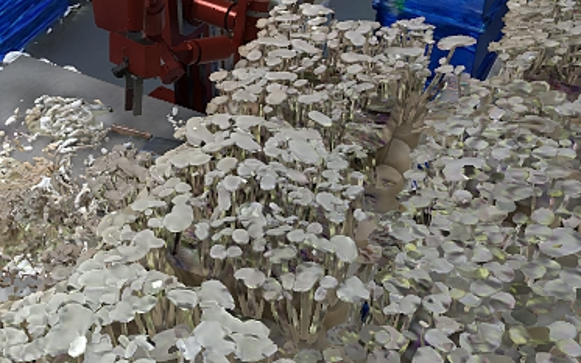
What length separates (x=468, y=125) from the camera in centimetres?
176.9

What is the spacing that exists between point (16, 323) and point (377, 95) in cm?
98.8

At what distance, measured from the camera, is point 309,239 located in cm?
142.2

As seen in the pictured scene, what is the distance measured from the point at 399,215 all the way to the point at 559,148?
375 mm

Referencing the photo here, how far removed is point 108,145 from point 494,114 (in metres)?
0.971

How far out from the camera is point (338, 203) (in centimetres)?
143.6

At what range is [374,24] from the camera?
2.001m

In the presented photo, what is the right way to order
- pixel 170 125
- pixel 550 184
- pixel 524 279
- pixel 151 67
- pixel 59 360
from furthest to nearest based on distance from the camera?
pixel 170 125, pixel 151 67, pixel 550 184, pixel 524 279, pixel 59 360

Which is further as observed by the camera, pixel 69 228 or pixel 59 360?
pixel 69 228

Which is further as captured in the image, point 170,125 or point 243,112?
point 170,125

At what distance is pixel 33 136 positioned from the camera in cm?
209.2

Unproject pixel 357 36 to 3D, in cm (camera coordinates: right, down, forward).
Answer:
(15.9, -34.6, 191.4)

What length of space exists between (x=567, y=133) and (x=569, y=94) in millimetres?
394

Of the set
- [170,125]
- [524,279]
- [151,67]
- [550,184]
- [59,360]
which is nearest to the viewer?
[59,360]

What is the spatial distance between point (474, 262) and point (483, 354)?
20.6cm

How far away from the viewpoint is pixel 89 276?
1354 millimetres

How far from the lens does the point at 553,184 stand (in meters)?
1.650

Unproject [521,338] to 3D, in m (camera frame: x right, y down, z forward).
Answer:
(0.370, 0.252, 1.348)

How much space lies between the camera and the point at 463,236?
154.3 centimetres

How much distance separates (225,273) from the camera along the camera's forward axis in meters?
1.480

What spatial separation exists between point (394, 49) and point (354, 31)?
0.343ft

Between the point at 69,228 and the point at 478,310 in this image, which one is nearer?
the point at 478,310

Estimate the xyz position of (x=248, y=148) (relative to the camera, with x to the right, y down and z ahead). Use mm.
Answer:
(-84, -66, 1600)
